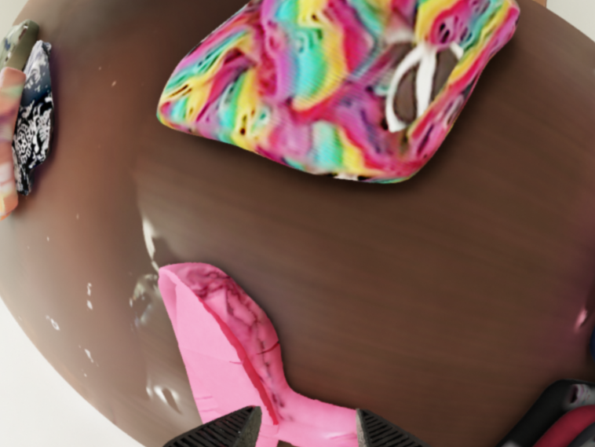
Give me the depth of the bright pink garment at (207,338).
A. 119 mm
B. 219 mm
-> B
Looking at this photo, what's the depth of the point at (172,31)?
A. 225 mm
B. 394 mm
-> A
Tell which is farther away: the orange patterned garment at (13,198) or the point at (344,160).
A. the orange patterned garment at (13,198)
B. the point at (344,160)
-> A
What distance is the point at (585,153) from the camera at?
A. 223 mm
B. 150 mm
C. 101 mm
-> B
Along the optical axis, what's the offset from the point at (375,338) to the point at (30,127)?
A. 47 mm
B. 31 mm
C. 72 mm
-> A
Work out how far the rainbow striped garment at (386,35) is from the camera's viewpoint.
A. 132 mm
B. 66 mm
C. 93 mm
-> A
